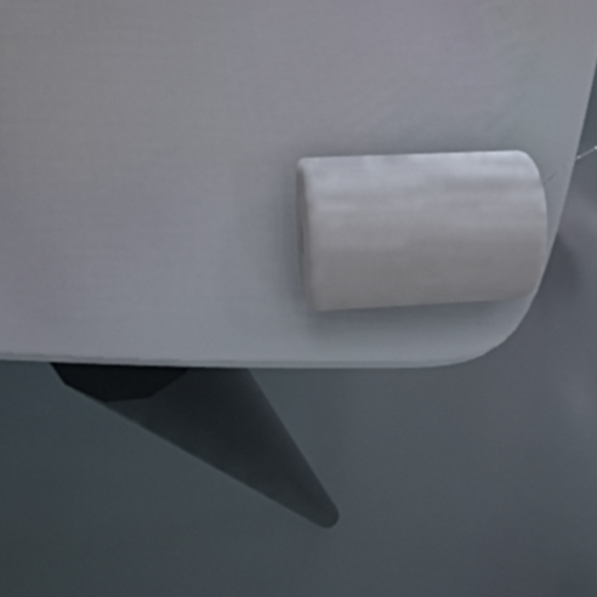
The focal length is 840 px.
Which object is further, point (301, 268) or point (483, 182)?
point (301, 268)

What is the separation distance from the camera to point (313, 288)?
21.3 centimetres

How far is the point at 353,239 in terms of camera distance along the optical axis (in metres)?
0.207

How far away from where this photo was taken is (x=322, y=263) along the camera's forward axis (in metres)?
0.208

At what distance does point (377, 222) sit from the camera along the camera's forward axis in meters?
0.207

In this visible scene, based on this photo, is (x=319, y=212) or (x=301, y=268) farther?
(x=301, y=268)

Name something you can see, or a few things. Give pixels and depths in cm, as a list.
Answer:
- small white roll (458, 216): 20.9 cm

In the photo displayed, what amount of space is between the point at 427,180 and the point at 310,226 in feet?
0.107

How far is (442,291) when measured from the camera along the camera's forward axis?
0.218 m

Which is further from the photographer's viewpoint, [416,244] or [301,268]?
[301,268]

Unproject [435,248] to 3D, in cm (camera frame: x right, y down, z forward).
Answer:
(3.4, -1.3, 20.9)

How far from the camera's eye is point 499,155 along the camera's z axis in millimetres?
220

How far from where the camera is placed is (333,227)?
0.678ft

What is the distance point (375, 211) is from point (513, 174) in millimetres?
38

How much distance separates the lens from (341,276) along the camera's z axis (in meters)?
0.210

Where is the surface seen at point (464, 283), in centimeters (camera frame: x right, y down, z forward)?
(4.3, -0.4, 21.6)
